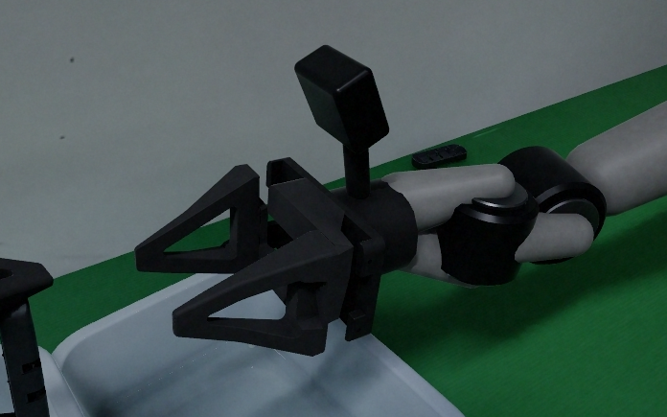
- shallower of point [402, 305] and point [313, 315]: point [313, 315]
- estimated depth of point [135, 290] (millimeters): 654
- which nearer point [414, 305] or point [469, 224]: point [469, 224]
